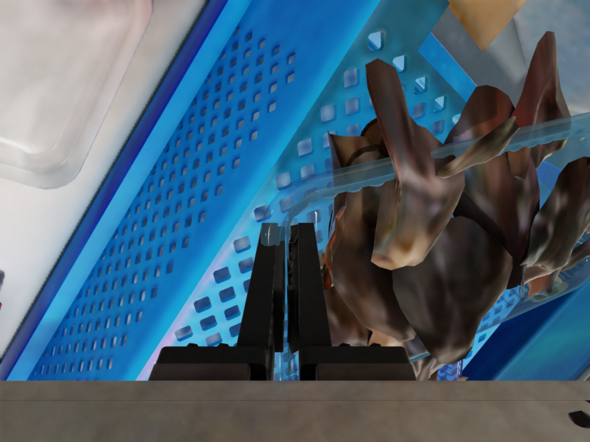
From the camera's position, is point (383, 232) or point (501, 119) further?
point (501, 119)

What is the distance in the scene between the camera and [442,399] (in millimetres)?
97

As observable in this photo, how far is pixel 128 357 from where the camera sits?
31.1 cm

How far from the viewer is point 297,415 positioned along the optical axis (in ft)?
0.305

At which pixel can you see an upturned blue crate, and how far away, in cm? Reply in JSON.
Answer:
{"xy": [320, 53], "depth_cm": 27.2}

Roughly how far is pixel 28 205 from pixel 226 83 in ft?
0.642

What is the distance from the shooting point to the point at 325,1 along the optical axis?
285 millimetres

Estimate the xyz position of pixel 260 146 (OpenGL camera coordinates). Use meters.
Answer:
(-0.021, 0.046, -0.284)

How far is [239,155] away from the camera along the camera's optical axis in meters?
0.296

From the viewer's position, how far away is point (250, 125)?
29.8 cm

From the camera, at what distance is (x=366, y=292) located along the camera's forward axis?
0.222 meters

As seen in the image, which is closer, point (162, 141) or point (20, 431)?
point (20, 431)

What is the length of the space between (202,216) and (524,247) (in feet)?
0.992

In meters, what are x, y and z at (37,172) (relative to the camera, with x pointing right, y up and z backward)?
(-0.142, 0.027, -0.251)

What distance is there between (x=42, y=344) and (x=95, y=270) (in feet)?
0.287

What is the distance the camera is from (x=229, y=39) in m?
0.352

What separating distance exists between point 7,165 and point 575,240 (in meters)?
0.320

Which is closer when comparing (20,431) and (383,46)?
(20,431)
